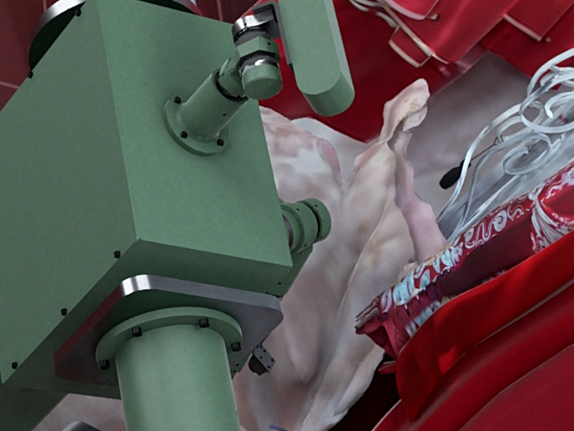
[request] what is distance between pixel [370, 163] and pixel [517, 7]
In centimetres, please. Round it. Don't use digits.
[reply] Thirty-six centimetres.
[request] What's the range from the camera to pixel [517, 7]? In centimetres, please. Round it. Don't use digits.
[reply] Three hundred two centimetres.
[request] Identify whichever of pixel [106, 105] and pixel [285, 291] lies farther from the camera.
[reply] Pixel [285, 291].
